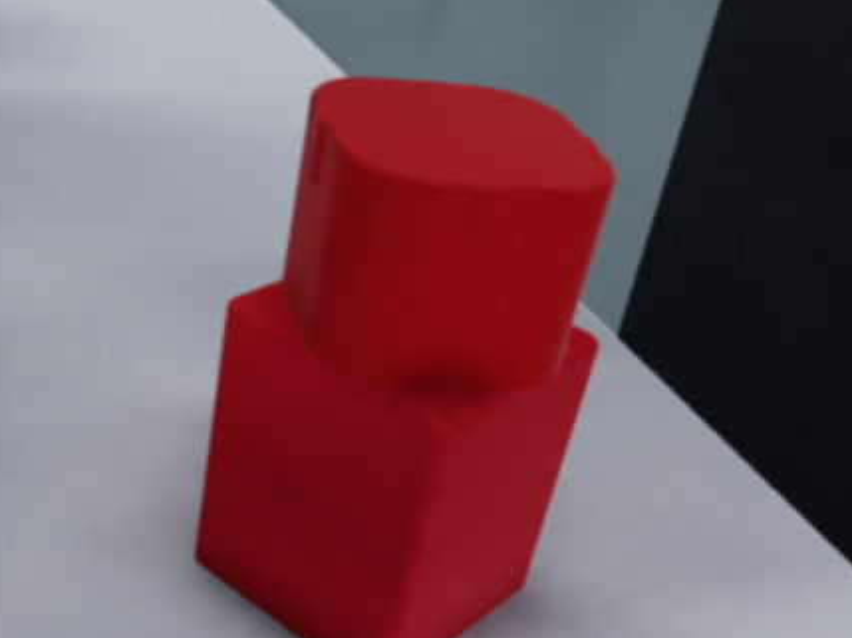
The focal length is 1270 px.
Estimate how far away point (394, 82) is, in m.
0.138
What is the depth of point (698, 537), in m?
0.179
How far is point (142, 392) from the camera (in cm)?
18.8
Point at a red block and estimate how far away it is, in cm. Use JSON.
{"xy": [404, 412], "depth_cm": 12.6}
